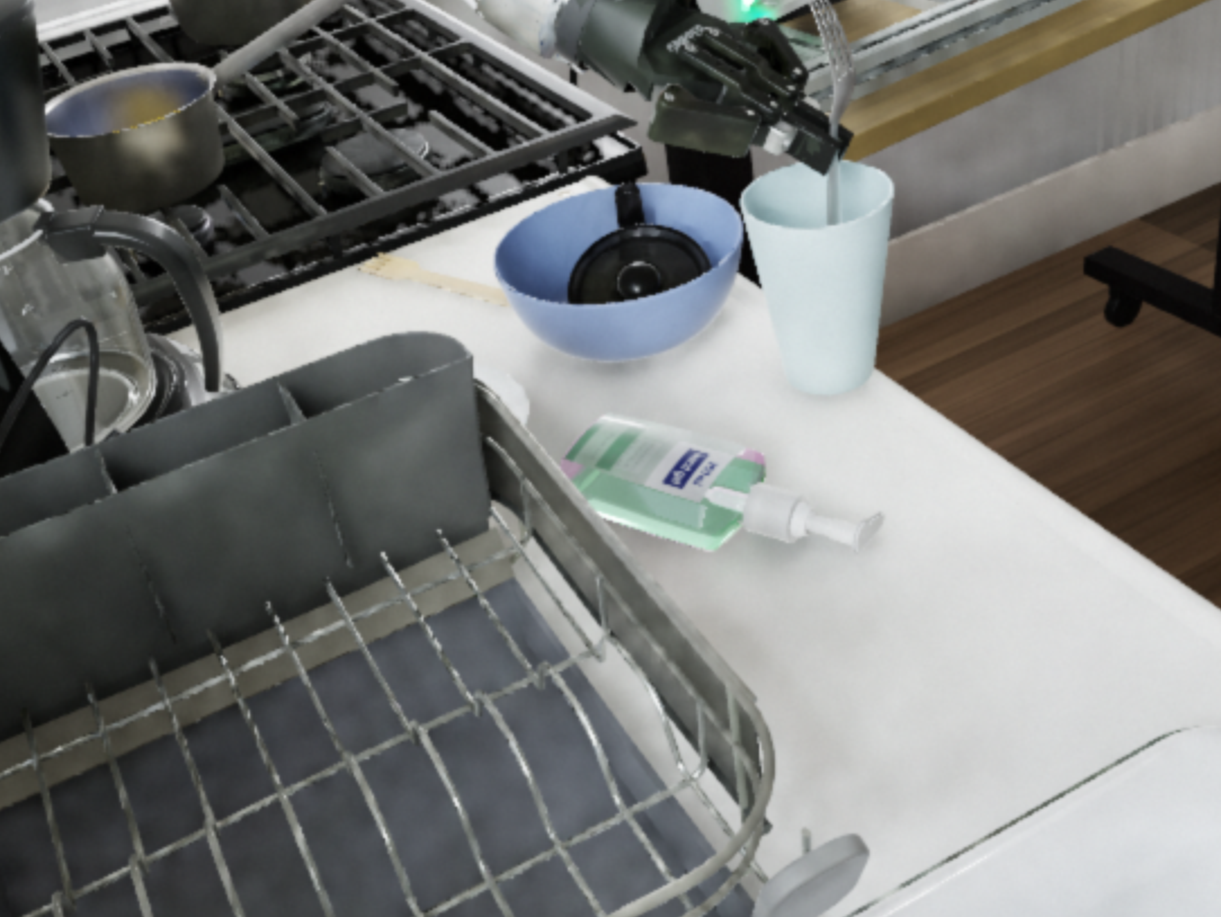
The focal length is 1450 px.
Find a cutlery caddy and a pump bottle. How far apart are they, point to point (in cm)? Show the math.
Cutlery caddy: at (82, 546), depth ≈ 66.6 cm
Pump bottle: at (652, 460), depth ≈ 80.4 cm
Gap across the image ≈ 27.3 cm
Depth gap = 80.4 - 66.6 = 13.8 cm
Straight-line distance = sqrt(gap across the image^2 + depth gap^2) = sqrt(27.3^2 + 13.8^2) = 30.6 cm
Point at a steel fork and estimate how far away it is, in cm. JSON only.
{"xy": [841, 77], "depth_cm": 79.6}
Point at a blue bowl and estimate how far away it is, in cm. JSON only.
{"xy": [555, 244], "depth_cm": 105.0}
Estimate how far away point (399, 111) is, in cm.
134.3
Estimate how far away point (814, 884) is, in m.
0.458
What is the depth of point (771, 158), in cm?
236.1
